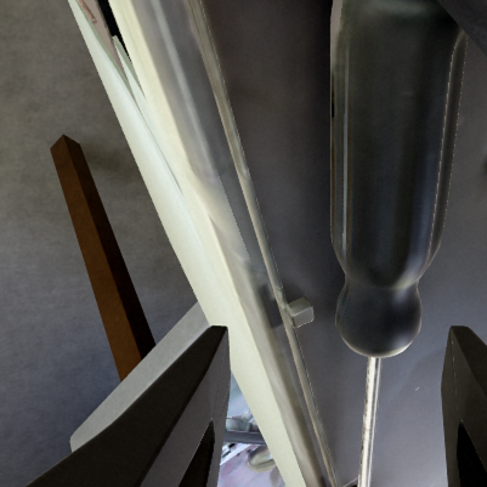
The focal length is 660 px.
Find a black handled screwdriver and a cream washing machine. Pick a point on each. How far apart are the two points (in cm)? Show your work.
Black handled screwdriver: at (397, 156), depth ≈ 12.8 cm
Cream washing machine: at (186, 140), depth ≈ 14.1 cm
Offset in the image plane ≈ 4.4 cm
Depth offset = 14.1 - 12.8 = 1.3 cm
Distance = sqrt(offset in the image plane^2 + depth offset^2) = sqrt(4.4^2 + 1.3^2) = 4.6 cm
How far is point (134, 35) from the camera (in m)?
0.136
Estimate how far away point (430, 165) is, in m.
0.130
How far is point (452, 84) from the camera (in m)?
0.126
